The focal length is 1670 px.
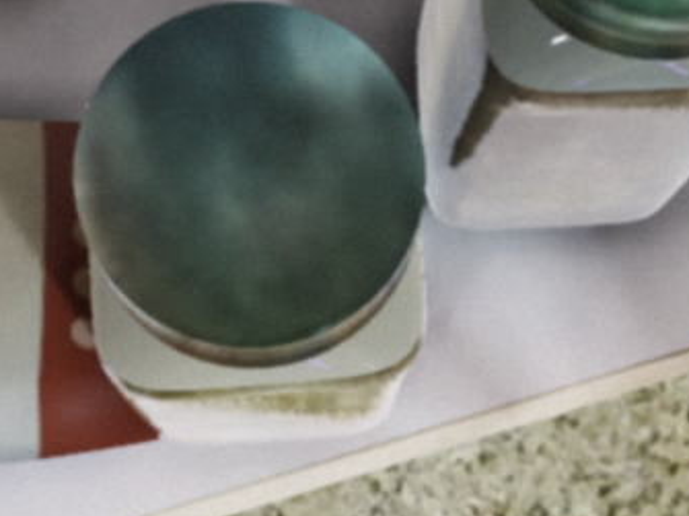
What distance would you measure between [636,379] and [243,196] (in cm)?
16.5

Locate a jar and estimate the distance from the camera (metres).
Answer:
(574, 68), 0.227 metres

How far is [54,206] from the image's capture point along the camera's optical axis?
0.303 metres

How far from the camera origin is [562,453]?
37.86 inches

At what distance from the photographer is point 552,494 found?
3.139 ft

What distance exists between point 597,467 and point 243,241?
0.787 metres

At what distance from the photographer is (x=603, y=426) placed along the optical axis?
37.99 inches

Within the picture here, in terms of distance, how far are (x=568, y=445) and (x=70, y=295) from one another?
689mm

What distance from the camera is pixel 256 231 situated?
0.200 m

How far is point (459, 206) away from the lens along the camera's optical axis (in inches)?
11.76

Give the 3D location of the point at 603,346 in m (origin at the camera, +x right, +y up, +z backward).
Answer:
(0.048, -0.017, -0.313)

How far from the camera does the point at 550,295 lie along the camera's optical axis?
0.315m

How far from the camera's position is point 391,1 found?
32.6cm

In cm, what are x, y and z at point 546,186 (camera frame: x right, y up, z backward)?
(3.4, 1.2, -28.2)
